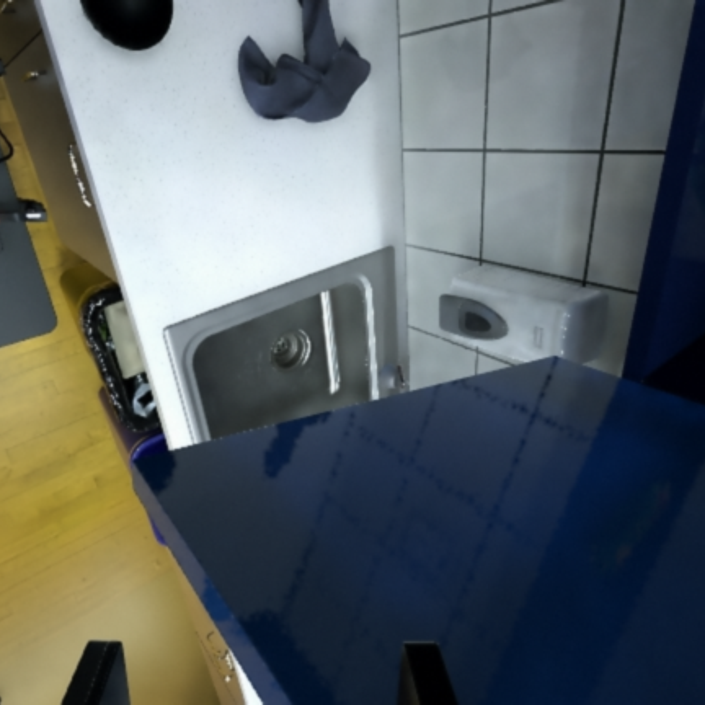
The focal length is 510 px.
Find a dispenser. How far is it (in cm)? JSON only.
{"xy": [451, 312], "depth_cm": 94.9}
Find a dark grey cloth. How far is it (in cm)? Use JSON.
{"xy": [325, 70], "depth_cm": 85.1}
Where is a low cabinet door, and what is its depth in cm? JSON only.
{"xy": [49, 167], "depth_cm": 117.4}
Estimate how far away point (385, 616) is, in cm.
19.2
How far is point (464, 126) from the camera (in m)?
0.91
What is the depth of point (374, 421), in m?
0.34
